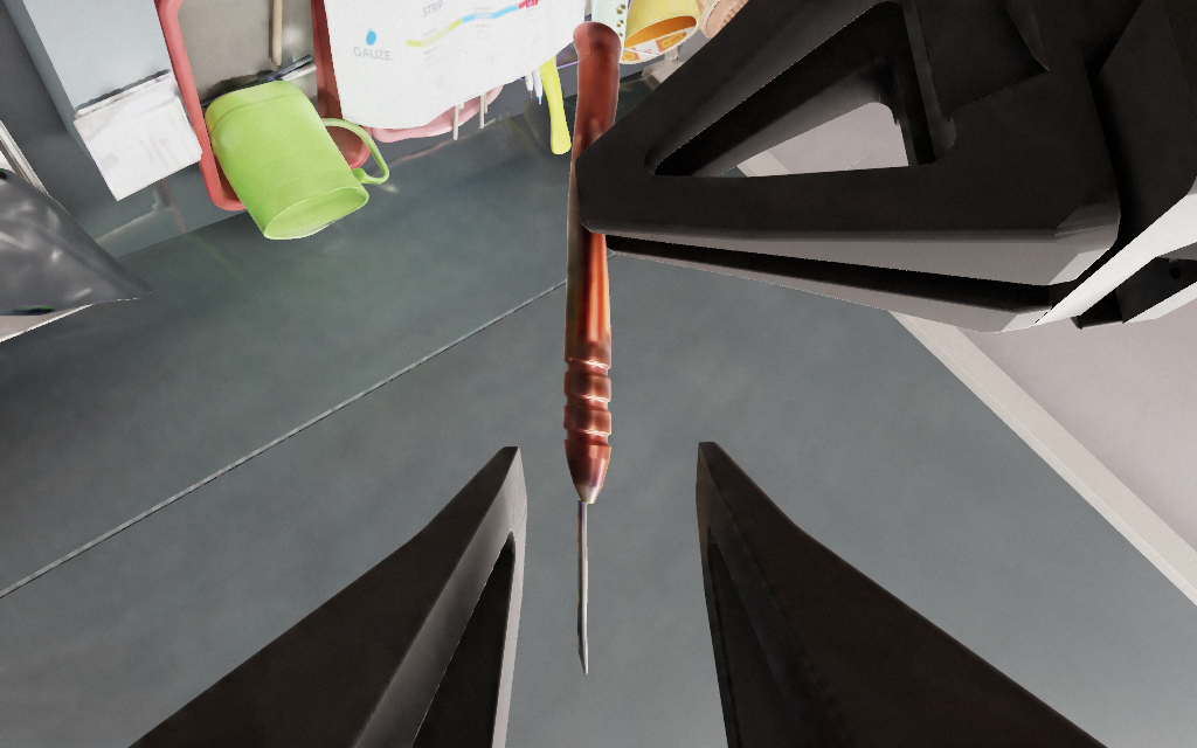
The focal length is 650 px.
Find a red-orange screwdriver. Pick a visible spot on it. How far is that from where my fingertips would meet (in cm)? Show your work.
Where the fingertips would meet: at (609, 470), depth ≈ 11.8 cm
Red-orange screwdriver: at (587, 350), depth ≈ 12.1 cm
Forward = object depth - fingertip depth = 12.1 - 11.8 = 0.3 cm
Right of the fingertips ≈ -0.4 cm
Down from the fingertips ≈ -2.2 cm
Distance = √(forward² + right² + down²) = √(0.3² + (-0.4)² + (-2.2)²) = 2.3 cm
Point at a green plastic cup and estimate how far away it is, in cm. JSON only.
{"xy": [281, 186], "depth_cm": 44.6}
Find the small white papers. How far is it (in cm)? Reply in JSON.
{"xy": [137, 144], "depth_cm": 38.3}
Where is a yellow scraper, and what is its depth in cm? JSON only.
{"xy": [551, 69], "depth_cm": 59.5}
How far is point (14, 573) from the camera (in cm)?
39.9
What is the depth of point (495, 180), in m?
0.671
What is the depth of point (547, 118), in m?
0.741
